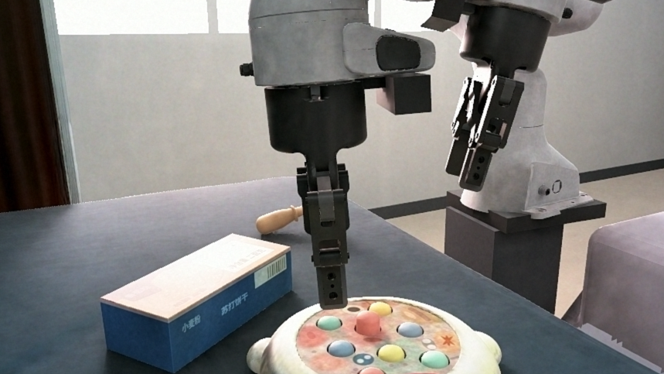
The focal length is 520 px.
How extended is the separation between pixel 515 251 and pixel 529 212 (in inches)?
2.80

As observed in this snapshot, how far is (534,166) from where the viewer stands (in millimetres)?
830

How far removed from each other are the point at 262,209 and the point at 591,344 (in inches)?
23.24

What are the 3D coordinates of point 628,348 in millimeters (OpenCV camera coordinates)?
(409, 222, 725)

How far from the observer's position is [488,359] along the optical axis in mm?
420

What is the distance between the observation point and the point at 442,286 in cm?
64.4

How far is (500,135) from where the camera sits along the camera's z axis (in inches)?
17.91

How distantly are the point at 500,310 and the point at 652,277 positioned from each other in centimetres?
24.8

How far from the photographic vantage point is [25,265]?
722 mm

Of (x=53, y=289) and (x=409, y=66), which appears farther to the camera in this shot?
(x=53, y=289)

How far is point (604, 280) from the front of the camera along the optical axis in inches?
29.30

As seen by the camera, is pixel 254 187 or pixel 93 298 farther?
pixel 254 187

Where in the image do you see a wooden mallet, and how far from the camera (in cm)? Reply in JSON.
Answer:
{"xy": [278, 216], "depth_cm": 81.7}

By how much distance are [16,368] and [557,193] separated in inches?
31.30

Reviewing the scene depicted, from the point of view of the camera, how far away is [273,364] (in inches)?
16.45

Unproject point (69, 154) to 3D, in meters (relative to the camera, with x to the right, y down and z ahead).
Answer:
(-0.518, -0.064, 1.017)

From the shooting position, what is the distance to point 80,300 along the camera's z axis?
0.62 metres

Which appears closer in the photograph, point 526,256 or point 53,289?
point 53,289
